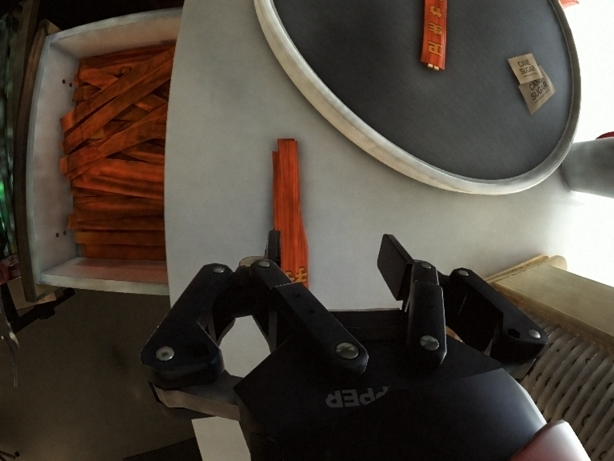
Measure the gap from the fingertips to the round grey tray near [403, 122].
(a) 24.3cm (b) 13.9cm (c) 42.5cm
b

What is the depth value of the orange stick packet near [141, 190]?
(a) 75.2cm (b) 16.5cm (c) 35.2cm
c

Is the point at [560, 78] inside 30cm of the manipulator's finger tips?
(a) No (b) Yes
a

The point at [154, 129] closer than 20cm to the fingertips?
(a) No (b) Yes
a

what's the forward distance to the point at [93, 162] from the fingertips along the tool axis
(a) 21.2cm (b) 12.8cm
a

